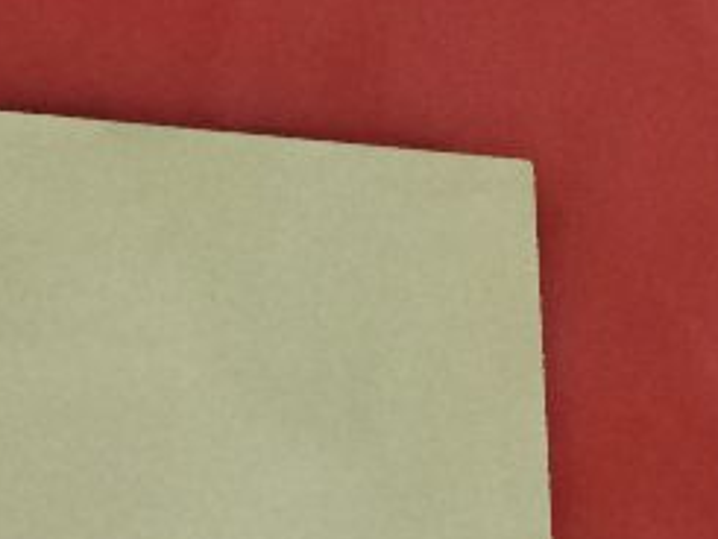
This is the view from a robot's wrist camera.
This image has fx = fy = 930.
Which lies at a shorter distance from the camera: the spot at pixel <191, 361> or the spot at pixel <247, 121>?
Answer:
the spot at pixel <191, 361>
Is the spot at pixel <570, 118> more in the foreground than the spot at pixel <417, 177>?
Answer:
no
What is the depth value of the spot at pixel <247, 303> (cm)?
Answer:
approximately 21.7 centimeters
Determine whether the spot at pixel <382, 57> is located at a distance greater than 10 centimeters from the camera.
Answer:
yes
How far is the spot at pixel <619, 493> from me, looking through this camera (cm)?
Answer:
approximately 28.4 centimeters
